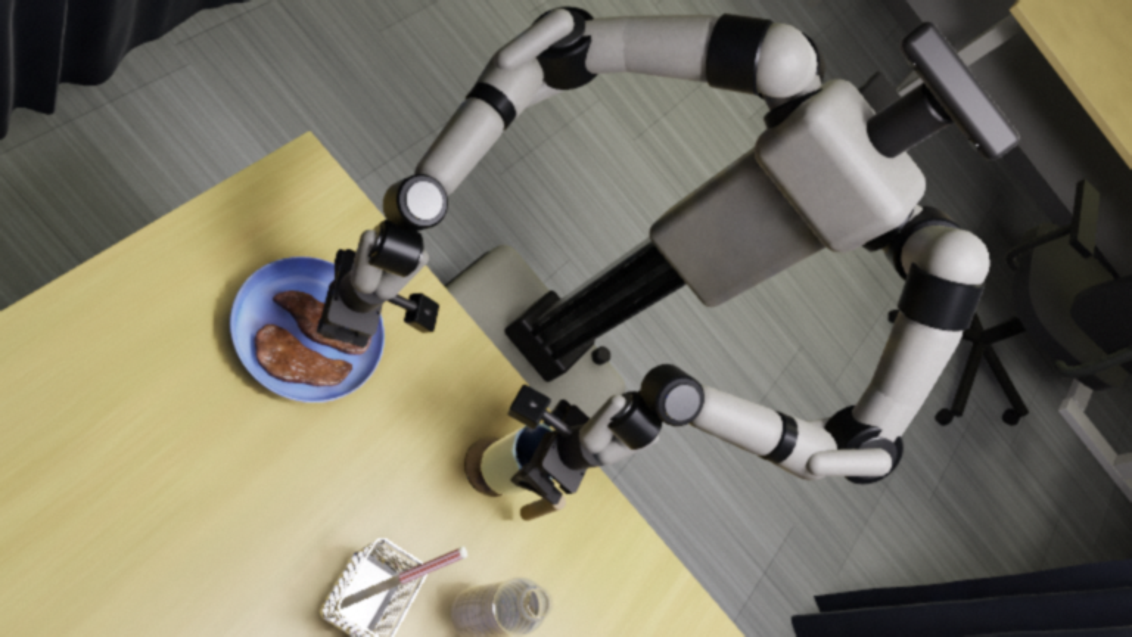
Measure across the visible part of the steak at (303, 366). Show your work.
Actual span ≈ 12.7 cm
Edges: (253, 340), (338, 384)
Span in the image = √((338 - 253)² + (384 - 340)²) = 96 px
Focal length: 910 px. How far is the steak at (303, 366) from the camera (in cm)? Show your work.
Distance = focal length · actual span / span in the image = 910 · 12.7 / 96 = 120.4 cm
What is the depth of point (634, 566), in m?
1.419
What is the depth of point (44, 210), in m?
1.853
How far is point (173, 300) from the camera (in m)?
1.201
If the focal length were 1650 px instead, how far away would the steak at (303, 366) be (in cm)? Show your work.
Distance = focal length · actual span / span in the image = 1650 · 12.7 / 96 = 218.3 cm
